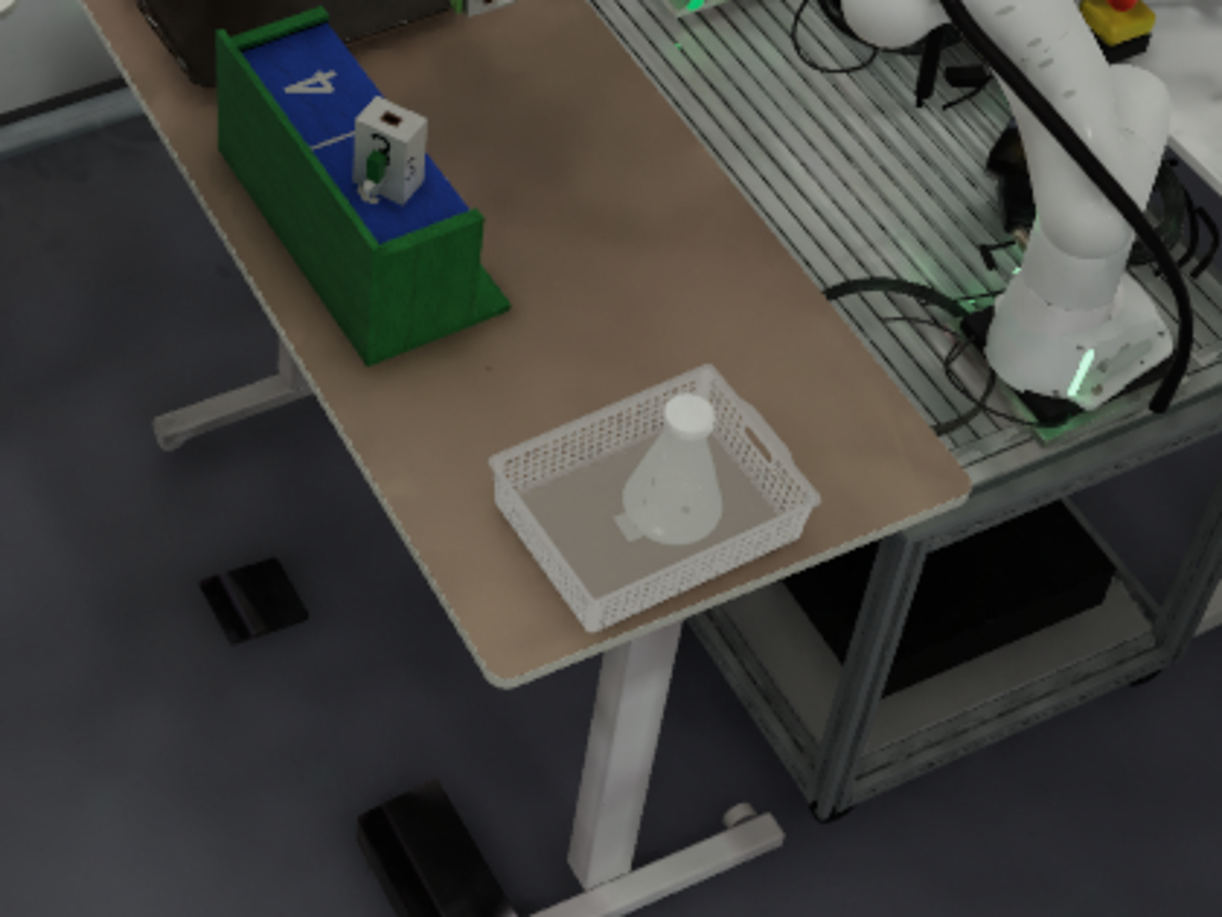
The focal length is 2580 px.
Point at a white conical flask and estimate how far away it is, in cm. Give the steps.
Pixel: (691, 505)
Endpoints: (637, 468), (720, 509)
Size in pixels = sqrt((720 - 637)**2 + (509 - 468)**2) = 93 px
True size ~ 10.1 cm
Depth = focal length * true size / size in pixels = 2580 * 10.1 / 93 = 280.2 cm
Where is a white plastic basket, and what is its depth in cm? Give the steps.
Pixel: (557, 522)
Endpoints: (529, 550), (776, 436)
Size in pixels = sqrt((776 - 529)**2 + (550 - 436)**2) = 272 px
True size ~ 29.6 cm
Depth = focal length * true size / size in pixels = 2580 * 29.6 / 272 = 280.8 cm
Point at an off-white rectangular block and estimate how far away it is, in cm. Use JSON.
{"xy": [376, 129], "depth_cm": 282.5}
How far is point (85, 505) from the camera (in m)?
3.91
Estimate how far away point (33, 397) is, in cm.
405.0
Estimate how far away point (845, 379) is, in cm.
292.7
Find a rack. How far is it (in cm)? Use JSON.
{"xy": [411, 272], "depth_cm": 285.3}
